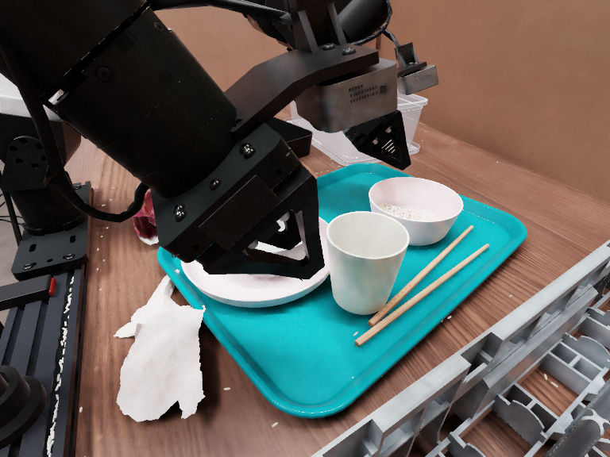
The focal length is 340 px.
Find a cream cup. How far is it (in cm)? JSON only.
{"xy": [364, 243], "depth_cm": 36.7}
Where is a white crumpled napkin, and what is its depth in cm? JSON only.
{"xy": [165, 324], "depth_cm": 31.5}
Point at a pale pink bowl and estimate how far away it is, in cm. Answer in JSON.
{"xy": [431, 194], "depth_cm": 49.2}
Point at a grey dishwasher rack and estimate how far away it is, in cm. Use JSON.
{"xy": [572, 294], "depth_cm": 26.2}
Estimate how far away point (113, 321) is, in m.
0.349
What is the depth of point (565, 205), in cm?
53.9
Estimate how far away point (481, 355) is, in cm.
21.6
